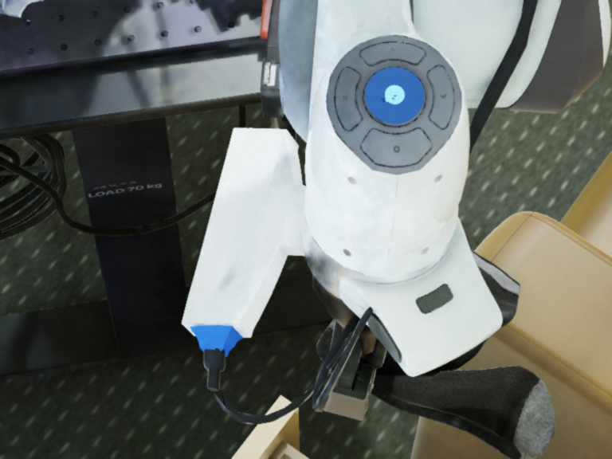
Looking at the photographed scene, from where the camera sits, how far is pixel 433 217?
984mm

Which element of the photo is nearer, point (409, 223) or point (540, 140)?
point (409, 223)

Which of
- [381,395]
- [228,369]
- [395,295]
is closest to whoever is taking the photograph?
[395,295]

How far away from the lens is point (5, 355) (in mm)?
2017

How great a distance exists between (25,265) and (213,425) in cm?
29.2

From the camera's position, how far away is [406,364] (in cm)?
105.0

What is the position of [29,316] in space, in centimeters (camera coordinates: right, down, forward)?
(-30.1, 9.5, 203.6)

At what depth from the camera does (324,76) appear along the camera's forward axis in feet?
3.119

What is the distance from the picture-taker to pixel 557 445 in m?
1.471

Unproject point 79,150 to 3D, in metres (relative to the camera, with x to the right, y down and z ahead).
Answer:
(-0.191, -0.067, 1.576)

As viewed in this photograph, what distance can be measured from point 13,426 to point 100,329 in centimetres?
14.9

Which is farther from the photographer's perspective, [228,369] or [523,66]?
[228,369]

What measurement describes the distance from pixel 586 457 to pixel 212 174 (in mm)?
843

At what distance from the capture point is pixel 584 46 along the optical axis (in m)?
1.007

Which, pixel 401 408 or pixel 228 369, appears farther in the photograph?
pixel 228 369

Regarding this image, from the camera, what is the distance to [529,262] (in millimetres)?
1387

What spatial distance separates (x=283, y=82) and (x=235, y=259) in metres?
0.129

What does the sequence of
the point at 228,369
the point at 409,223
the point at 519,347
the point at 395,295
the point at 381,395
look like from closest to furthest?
the point at 409,223
the point at 395,295
the point at 381,395
the point at 519,347
the point at 228,369

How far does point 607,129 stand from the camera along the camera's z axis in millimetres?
2210

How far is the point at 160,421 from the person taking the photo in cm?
206.0

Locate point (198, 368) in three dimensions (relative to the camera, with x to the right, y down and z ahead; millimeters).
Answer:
(-120, 155, 2086)

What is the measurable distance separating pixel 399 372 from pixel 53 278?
96.9 centimetres

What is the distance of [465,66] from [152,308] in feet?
3.102
